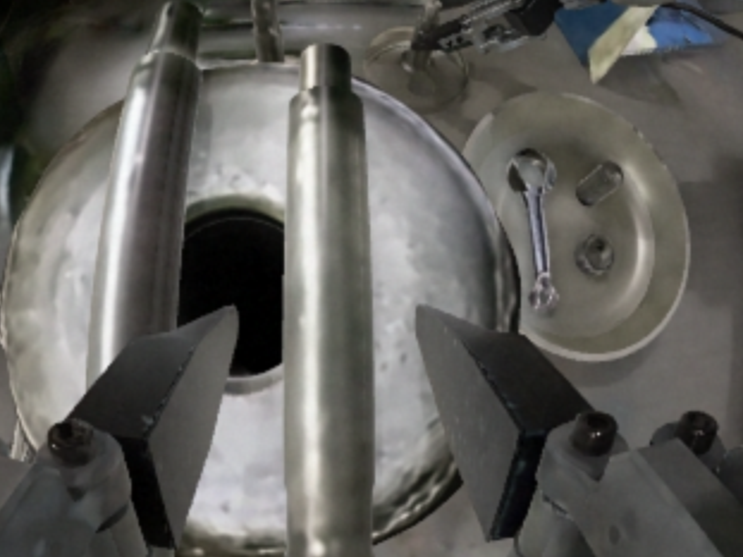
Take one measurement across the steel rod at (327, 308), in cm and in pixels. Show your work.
Real span: about 2.1 cm
Edge pixels: (284, 308), (372, 308)
Span in the image = 372 - 284 = 88 px
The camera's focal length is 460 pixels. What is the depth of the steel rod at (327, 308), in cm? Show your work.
Distance from the camera = focal length * real span / span in the image = 460 * 2.1 / 88 = 11.0 cm
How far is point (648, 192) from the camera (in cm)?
34.5
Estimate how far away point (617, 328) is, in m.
0.309
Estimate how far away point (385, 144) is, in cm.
14.5
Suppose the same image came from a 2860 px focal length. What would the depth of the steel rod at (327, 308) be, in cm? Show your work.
Distance from the camera = focal length * real span / span in the image = 2860 * 2.1 / 88 = 68.2 cm
